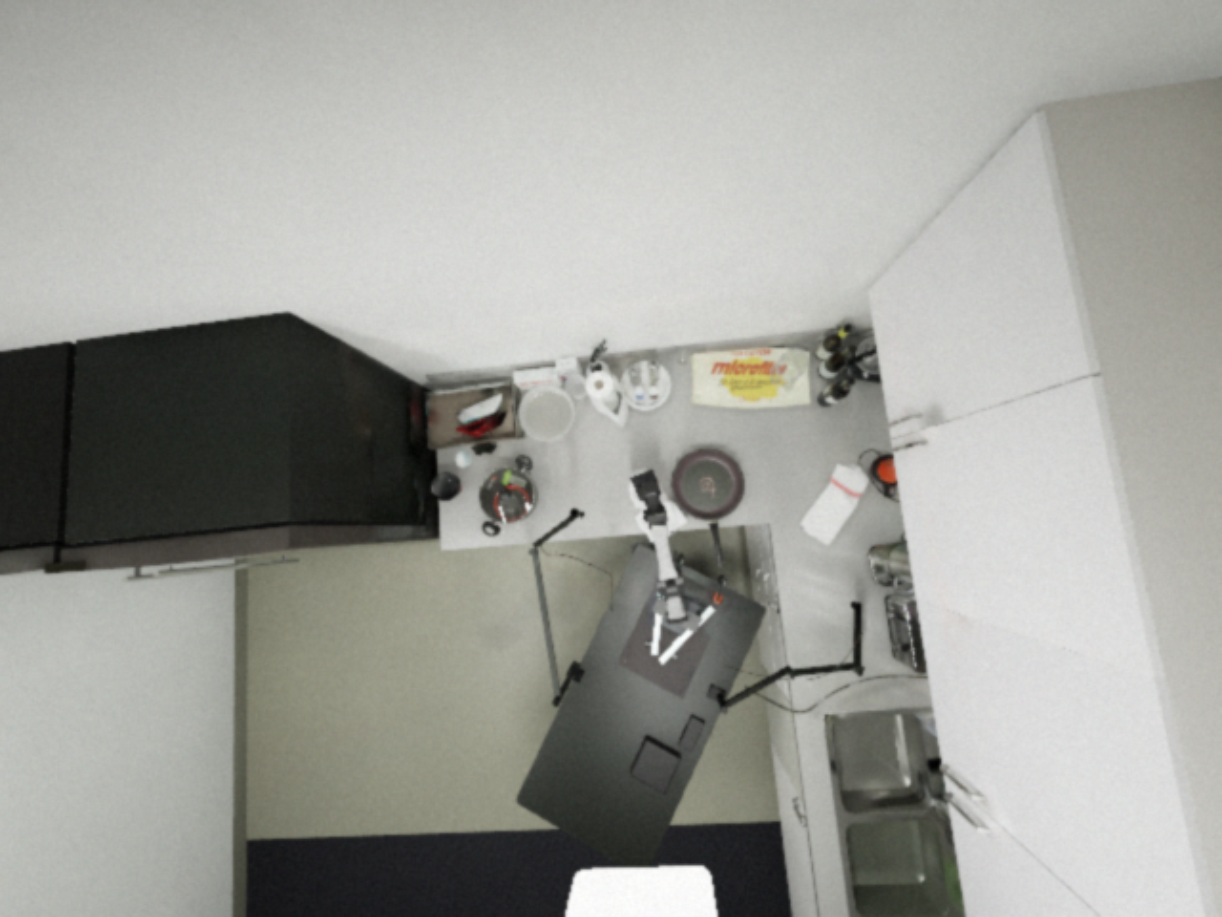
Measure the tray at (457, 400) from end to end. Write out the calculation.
Real span: about 41.2 cm
Edge pixels: (426, 421), (515, 409)
Apparent span = sqrt((515 - 426)^2 + (421 - 409)^2) = 90 px
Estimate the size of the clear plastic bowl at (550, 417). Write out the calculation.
Real span: about 25.9 cm
Edge pixels: (546, 384), (546, 441)
Apparent span = 441 - 384 = 57 px
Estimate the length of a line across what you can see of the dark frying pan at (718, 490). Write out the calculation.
Real span: about 26.5 cm
Edge pixels: (693, 517), (744, 482)
Apparent span = sqrt((744 - 693)^2 + (517 - 482)^2) = 62 px
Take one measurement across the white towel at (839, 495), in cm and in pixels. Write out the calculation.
Real span: about 36.2 cm
Edge pixels: (814, 536), (858, 466)
Apparent span = sqrt((858 - 814)^2 + (536 - 466)^2) = 83 px
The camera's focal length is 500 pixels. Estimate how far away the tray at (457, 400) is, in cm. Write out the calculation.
Distance from the camera = focal length * real span / apparent span = 500 * 41.2 / 90 = 228.9 cm
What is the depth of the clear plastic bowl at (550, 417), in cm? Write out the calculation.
Distance from the camera = focal length * real span / apparent span = 500 * 25.9 / 57 = 227.2 cm
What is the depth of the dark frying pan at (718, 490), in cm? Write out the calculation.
Distance from the camera = focal length * real span / apparent span = 500 * 26.5 / 62 = 213.7 cm
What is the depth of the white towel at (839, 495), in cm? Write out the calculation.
Distance from the camera = focal length * real span / apparent span = 500 * 36.2 / 83 = 218.1 cm
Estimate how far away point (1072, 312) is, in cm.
92.2
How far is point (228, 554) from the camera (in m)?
1.458
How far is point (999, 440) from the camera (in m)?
1.146
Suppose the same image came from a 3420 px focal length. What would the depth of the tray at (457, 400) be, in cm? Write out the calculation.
Distance from the camera = focal length * real span / apparent span = 3420 * 41.2 / 90 = 1565.6 cm
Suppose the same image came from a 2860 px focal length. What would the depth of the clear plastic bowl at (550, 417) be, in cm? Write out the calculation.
Distance from the camera = focal length * real span / apparent span = 2860 * 25.9 / 57 = 1299.5 cm
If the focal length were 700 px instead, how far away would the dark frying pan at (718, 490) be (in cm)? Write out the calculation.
Distance from the camera = focal length * real span / apparent span = 700 * 26.5 / 62 = 299.2 cm
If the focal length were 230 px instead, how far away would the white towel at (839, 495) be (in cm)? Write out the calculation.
Distance from the camera = focal length * real span / apparent span = 230 * 36.2 / 83 = 100.3 cm
